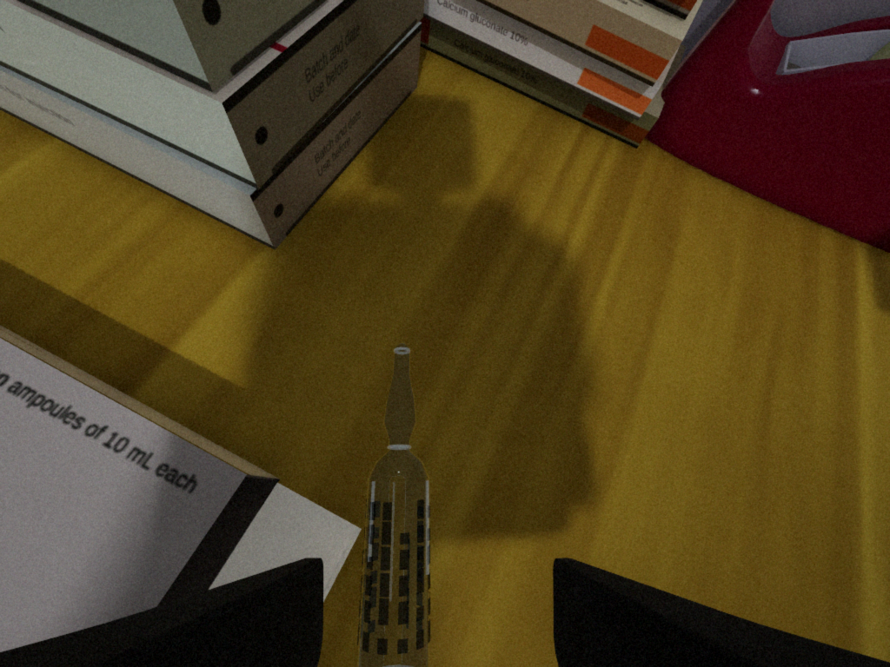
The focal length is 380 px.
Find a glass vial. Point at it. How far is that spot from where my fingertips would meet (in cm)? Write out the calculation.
Where the fingertips would meet: pixel (438, 599), depth ~ 6.0 cm
Glass vial: pixel (400, 511), depth ~ 9.2 cm
Ahead = object depth - fingertip depth = 9.2 - 6.0 = 3.2 cm
Right of the fingertips ~ -1.0 cm
Down from the fingertips ~ 0.1 cm
Total distance = sqrt(ahead**2 + right**2 + down**2) = sqrt(3.2**2 + (-1.0)**2 + 0.1**2) = 3.4 cm
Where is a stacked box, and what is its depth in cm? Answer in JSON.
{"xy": [157, 102], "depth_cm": 9.5}
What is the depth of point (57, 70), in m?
0.103
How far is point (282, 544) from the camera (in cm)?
9.8
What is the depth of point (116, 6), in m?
0.076
